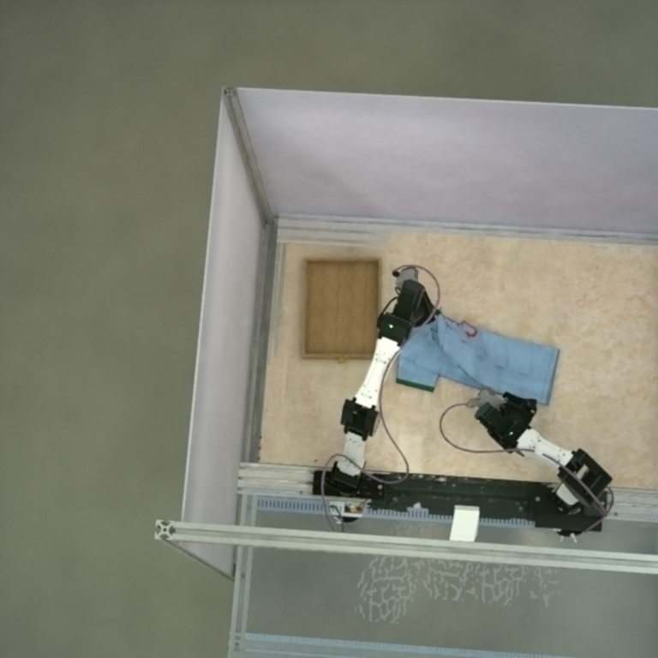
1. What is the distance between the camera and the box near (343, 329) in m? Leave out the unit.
4.23
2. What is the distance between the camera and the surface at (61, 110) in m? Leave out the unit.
5.28
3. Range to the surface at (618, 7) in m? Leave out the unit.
5.24
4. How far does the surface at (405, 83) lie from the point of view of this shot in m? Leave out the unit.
5.22
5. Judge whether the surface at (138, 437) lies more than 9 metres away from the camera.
nope
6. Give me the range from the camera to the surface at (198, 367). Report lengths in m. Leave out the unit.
3.28
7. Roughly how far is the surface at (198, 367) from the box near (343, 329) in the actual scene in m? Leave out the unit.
1.01
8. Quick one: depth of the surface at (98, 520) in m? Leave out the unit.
4.91
